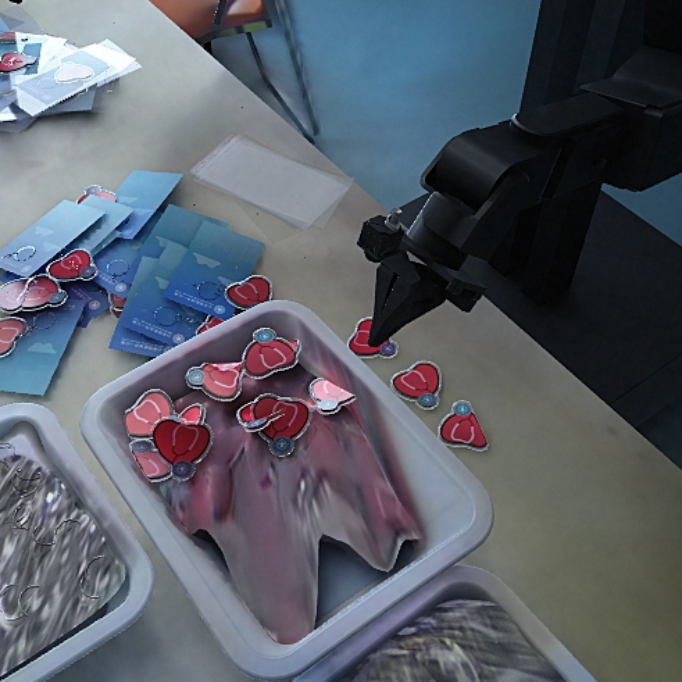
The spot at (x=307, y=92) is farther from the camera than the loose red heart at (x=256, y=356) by 1.4 metres.
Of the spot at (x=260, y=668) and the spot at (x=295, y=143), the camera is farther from the spot at (x=295, y=143).
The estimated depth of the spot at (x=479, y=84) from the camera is 2.5 metres.
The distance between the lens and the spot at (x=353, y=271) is 1.0 metres.
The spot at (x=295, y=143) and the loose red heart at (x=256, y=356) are 0.4 metres apart.
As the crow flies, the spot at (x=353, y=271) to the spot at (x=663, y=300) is 0.9 metres.
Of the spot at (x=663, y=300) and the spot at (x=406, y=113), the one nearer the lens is the spot at (x=663, y=300).
